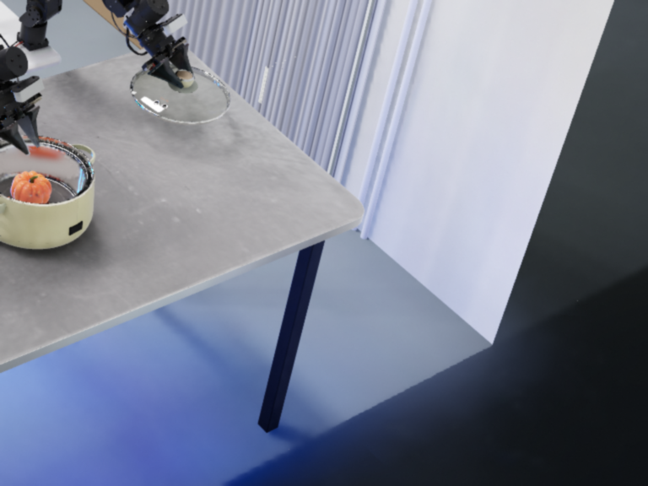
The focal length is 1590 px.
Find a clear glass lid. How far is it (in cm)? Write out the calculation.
Position in the image: (172, 105)
Opposite edges: (130, 86), (230, 102)
Apparent size = sqrt((230 - 130)^2 + (102 - 86)^2) = 101 px
Physical size: about 23.6 cm
Distance from the camera = focal length * physical size / apparent size = 1590 * 23.6 / 101 = 371.5 cm
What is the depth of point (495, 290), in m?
4.518
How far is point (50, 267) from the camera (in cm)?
328.7
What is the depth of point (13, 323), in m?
3.136
